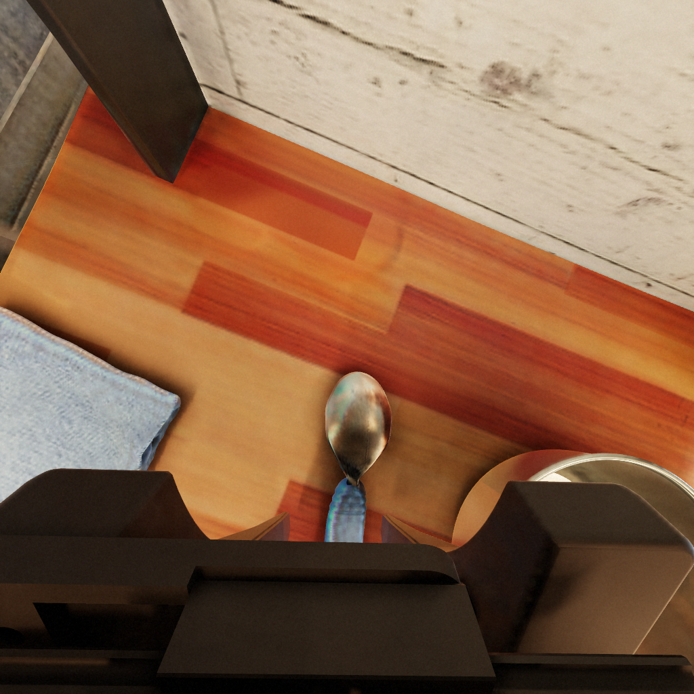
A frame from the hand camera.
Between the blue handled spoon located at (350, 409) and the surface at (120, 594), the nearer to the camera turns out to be the surface at (120, 594).
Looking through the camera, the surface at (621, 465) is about 0.143 m away.
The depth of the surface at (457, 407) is 0.167 m.
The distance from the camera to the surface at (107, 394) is 0.143 m.
